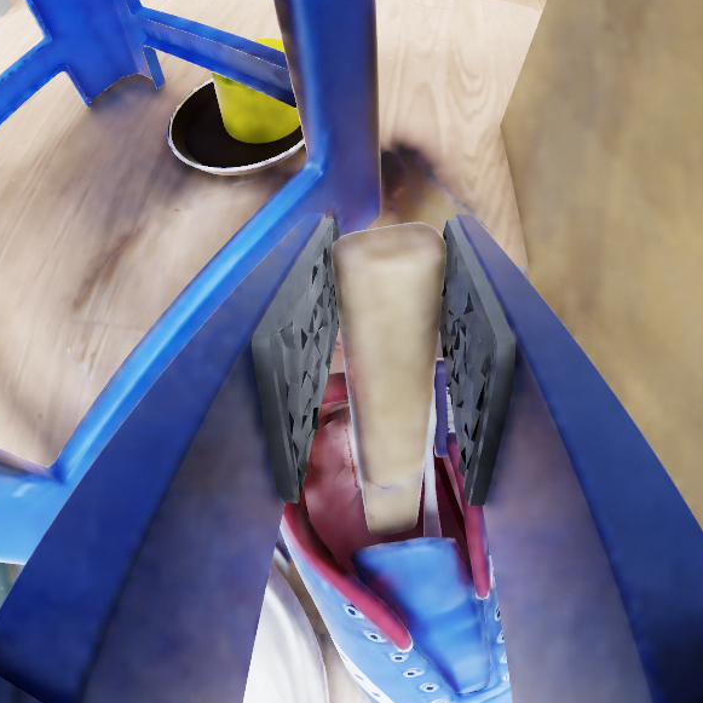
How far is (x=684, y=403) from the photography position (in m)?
0.11

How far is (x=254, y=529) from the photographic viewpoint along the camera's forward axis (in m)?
0.04

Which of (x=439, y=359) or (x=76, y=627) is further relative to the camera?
(x=439, y=359)

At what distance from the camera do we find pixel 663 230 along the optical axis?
11.6 centimetres

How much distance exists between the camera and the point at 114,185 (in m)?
0.27

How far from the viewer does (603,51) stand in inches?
5.18

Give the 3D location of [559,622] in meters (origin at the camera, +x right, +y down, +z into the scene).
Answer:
(0.014, 0.019, 0.025)

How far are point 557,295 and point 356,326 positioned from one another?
16.9cm

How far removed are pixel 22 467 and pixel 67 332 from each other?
0.16 m

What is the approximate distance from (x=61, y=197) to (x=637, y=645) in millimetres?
366

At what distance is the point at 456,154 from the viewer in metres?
0.28

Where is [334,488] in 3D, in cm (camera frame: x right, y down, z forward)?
(-0.9, 6.6, 21.0)

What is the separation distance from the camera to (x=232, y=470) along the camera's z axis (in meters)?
0.04

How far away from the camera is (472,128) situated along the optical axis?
294mm

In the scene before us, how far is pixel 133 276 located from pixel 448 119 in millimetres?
247

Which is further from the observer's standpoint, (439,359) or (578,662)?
(439,359)

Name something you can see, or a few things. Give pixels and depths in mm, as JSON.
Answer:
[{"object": "dark dish", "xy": [199, 137], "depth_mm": 281}, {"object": "beige elongated block", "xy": [376, 311], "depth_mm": 82}]

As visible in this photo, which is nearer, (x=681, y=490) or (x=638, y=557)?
(x=638, y=557)
